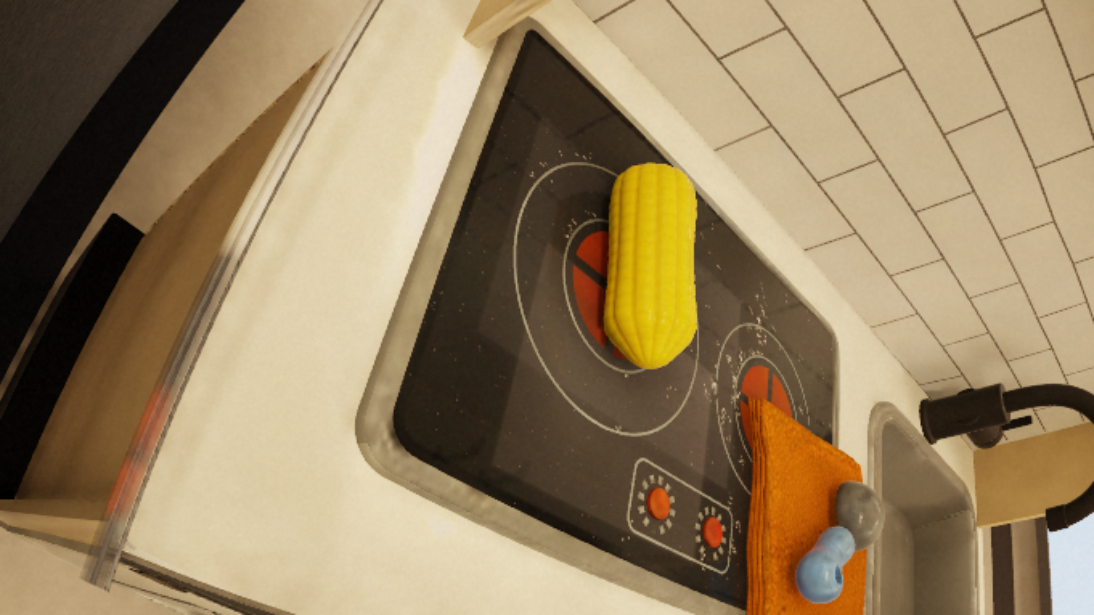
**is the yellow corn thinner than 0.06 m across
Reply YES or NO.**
YES

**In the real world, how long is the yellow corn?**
About 0.077 m

